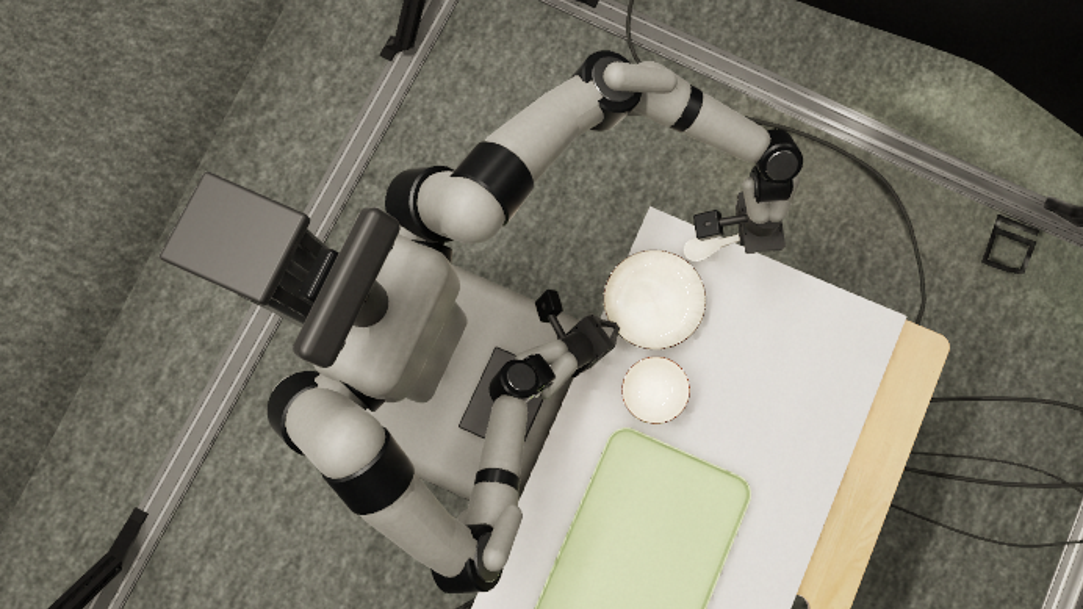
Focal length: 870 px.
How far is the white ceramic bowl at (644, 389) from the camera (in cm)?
147.5
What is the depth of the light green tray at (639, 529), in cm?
147.6
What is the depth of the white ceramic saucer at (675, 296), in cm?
154.2
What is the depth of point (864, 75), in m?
2.279
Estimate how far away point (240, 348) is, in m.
2.124
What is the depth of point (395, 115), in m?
2.241
